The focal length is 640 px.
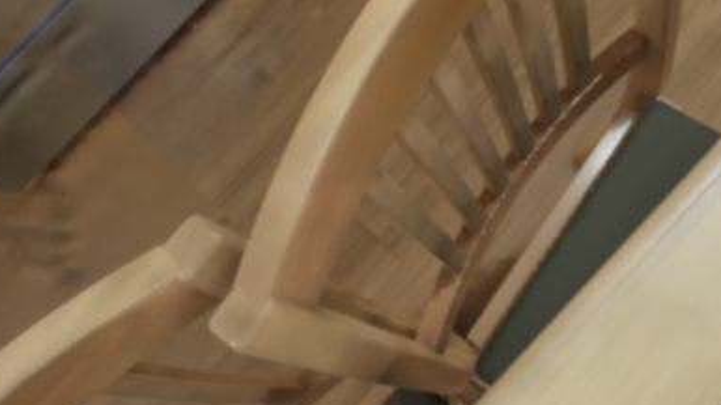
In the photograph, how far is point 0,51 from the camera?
1.19 meters

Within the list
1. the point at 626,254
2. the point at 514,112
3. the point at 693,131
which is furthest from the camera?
the point at 693,131

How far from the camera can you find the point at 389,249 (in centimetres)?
123.9

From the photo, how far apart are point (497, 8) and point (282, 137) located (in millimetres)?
517

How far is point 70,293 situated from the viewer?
139.8 centimetres

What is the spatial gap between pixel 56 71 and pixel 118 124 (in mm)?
192

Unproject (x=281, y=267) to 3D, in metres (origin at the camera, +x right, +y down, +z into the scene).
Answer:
(-0.041, 0.035, 0.355)

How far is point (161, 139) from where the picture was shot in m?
1.43

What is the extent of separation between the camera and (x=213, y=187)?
4.490 feet

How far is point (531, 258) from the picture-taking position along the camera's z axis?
0.75 meters

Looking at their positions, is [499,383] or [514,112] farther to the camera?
[514,112]

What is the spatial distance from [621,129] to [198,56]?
0.99 m

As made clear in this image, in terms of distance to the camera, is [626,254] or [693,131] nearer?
[626,254]

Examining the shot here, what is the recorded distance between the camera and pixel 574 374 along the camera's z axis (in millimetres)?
394

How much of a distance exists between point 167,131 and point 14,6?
0.37 m

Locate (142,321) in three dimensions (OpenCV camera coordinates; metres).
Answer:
(-0.121, 0.067, 0.387)

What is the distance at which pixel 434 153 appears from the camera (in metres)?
0.47

